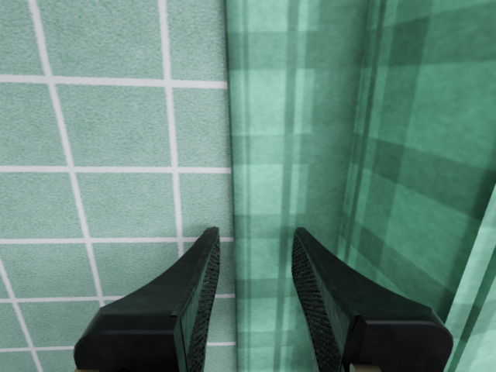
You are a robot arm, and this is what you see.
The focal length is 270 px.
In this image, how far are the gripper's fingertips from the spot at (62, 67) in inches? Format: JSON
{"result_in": 4.5}
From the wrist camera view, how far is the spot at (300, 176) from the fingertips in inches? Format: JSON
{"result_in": 1.6}
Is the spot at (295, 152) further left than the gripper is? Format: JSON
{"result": false}
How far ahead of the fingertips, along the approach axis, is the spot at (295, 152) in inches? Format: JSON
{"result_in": 0.3}
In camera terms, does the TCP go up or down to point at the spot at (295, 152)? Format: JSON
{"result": "up"}
